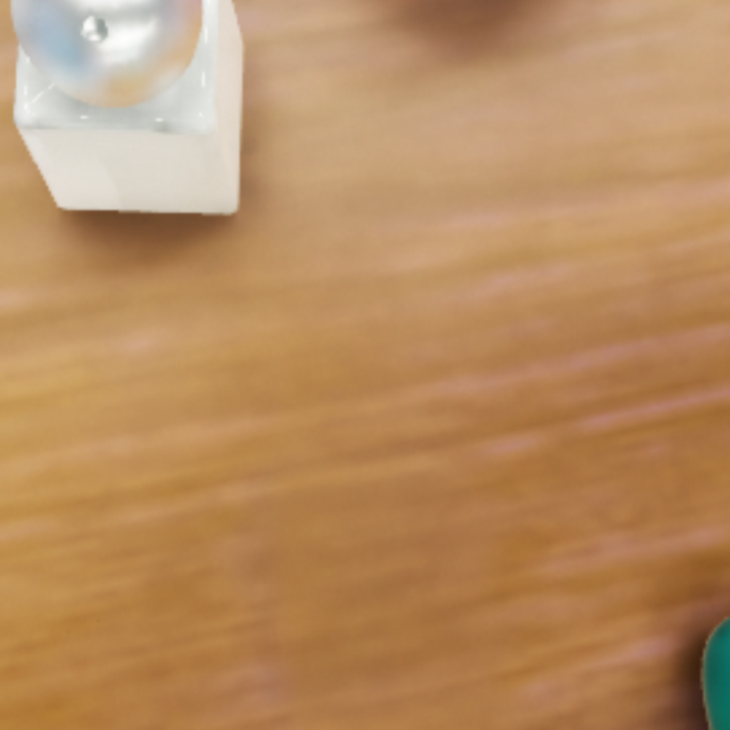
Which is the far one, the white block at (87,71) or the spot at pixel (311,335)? spot at pixel (311,335)
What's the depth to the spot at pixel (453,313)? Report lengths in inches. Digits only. 8.8
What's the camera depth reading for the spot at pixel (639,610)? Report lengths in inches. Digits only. 8.9
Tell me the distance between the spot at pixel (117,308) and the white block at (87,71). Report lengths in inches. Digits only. 3.1
